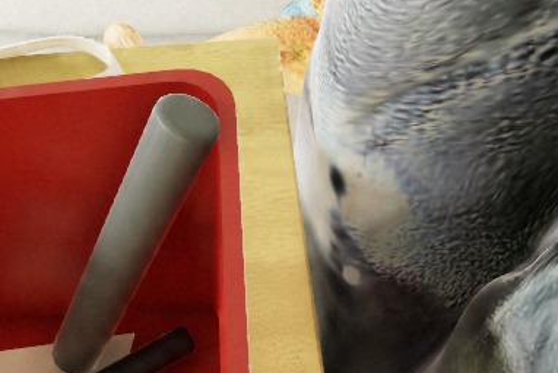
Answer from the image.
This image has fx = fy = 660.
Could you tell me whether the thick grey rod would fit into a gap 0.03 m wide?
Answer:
Yes.
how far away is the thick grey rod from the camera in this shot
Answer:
Roughly 0.159 m.
